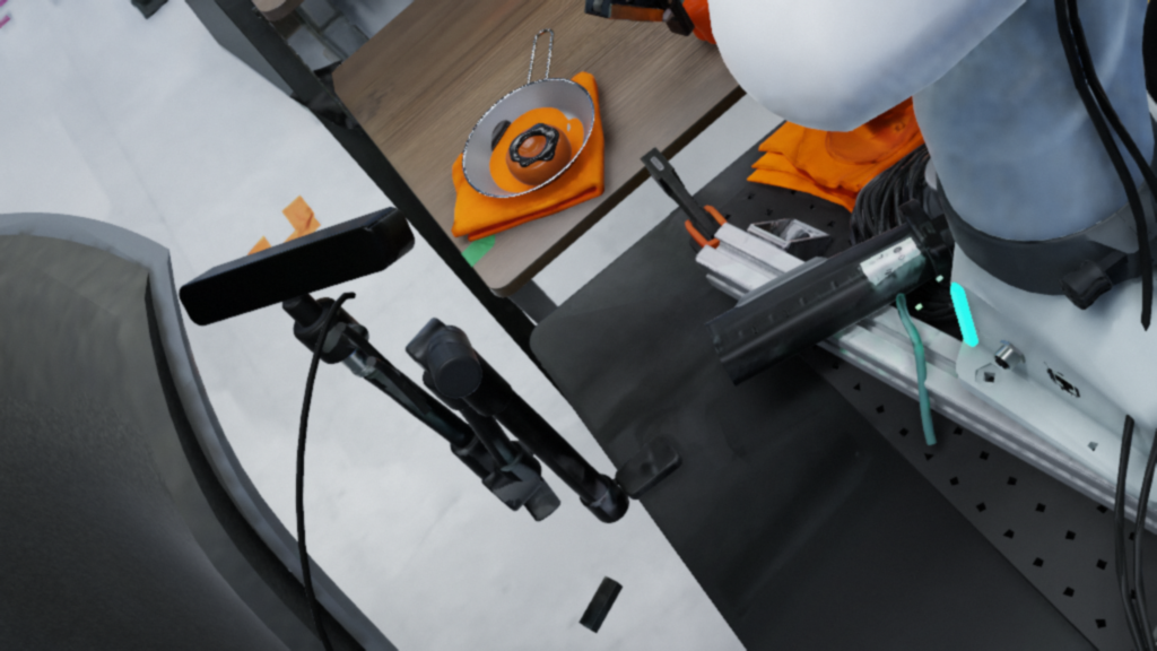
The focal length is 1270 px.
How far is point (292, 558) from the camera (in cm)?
73.7
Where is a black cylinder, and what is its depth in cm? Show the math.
Position in the image: (817, 303)
Endpoints: (817, 256), (851, 325)
Span in pixels = √((851 − 817)² + (325 − 256)²) = 77 px
Actual span ≈ 5.4 cm
Distance = focal length × actual span / span in pixels = 1270 × 5.4 / 77 = 89.1 cm
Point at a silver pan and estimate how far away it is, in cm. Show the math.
Position in the image: (507, 107)
Endpoints: (489, 196), (568, 79)
Span in pixels = √((568 − 489)² + (196 − 79)²) = 141 px
Actual span ≈ 13.5 cm
Distance = focal length × actual span / span in pixels = 1270 × 13.5 / 141 = 121.6 cm
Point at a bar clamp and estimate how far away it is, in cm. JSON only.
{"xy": [705, 218], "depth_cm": 100.7}
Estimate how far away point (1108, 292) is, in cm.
67.5
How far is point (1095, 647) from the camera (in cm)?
73.0
